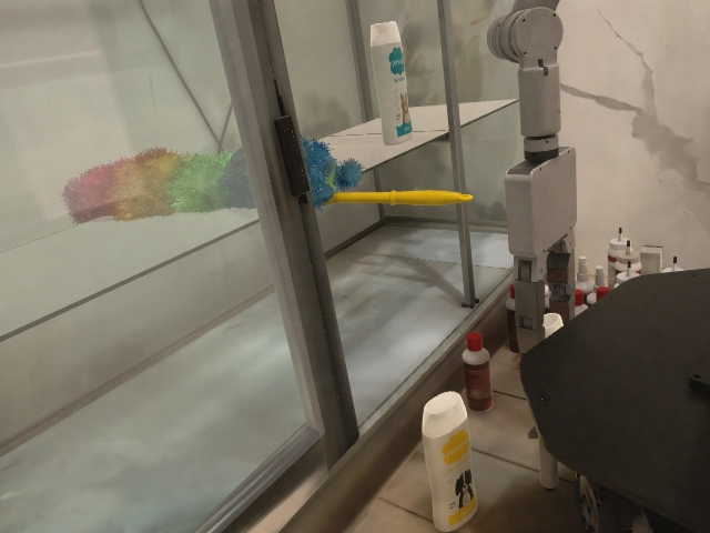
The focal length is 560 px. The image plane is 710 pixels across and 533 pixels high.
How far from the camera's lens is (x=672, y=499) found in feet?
1.54

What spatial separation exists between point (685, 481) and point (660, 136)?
98.5cm

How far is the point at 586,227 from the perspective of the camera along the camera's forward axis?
1429 millimetres

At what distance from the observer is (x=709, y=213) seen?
1.25 meters

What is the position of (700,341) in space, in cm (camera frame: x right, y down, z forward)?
(41.2, 8.9, 67.0)

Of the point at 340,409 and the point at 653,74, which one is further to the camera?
the point at 653,74

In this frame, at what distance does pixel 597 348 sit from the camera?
27.21 inches

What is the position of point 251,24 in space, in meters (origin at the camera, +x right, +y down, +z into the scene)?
(-0.107, -0.249, 0.581)

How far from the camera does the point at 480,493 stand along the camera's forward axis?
84.5cm

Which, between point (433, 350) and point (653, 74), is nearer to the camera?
point (433, 350)

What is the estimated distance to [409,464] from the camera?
92.6cm

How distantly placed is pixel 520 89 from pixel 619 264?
23.03 inches

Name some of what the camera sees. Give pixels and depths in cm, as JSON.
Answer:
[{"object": "yellow label bottle", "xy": [453, 509], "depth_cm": 77.5}, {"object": "duster", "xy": [330, 174], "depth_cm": 73.6}, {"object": "teal label bottle", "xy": [382, 36], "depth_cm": 92.2}, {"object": "red topped bottle", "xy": [476, 401], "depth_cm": 101.2}]

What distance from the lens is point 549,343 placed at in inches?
28.24

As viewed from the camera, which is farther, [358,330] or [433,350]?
[358,330]

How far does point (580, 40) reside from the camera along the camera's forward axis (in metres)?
1.27

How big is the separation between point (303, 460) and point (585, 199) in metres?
1.03

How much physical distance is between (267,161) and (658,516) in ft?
1.85
